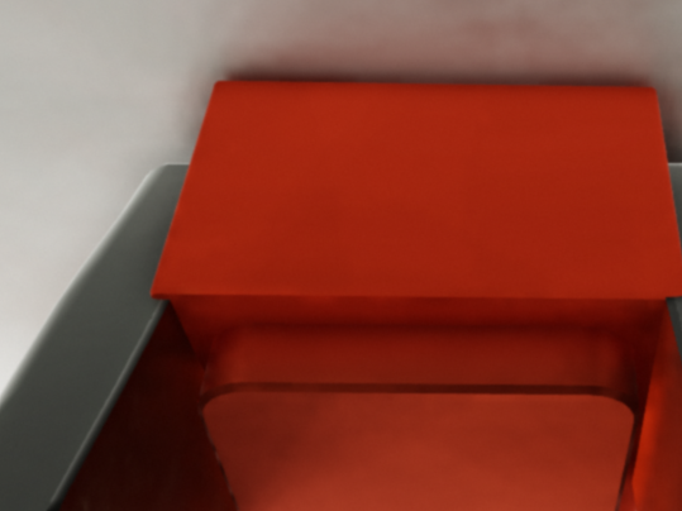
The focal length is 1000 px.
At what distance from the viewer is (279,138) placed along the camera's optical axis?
0.069m

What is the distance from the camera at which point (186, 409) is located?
0.065 metres

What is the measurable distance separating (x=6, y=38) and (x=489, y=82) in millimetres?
34

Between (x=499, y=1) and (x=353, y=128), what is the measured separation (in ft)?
0.043

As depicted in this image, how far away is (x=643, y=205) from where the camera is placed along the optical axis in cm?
6.2

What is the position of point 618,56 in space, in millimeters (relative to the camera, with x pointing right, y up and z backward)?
(19, 14, -68)

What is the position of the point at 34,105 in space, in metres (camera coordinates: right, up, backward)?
(-0.022, 0.011, -0.079)

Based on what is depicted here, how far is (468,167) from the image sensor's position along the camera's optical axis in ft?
0.215

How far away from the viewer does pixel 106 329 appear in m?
0.060

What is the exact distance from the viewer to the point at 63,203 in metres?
0.087

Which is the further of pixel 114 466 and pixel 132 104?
pixel 132 104

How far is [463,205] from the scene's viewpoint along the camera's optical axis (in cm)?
6.3

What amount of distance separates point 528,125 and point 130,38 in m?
0.028

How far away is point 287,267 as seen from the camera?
6.2 centimetres
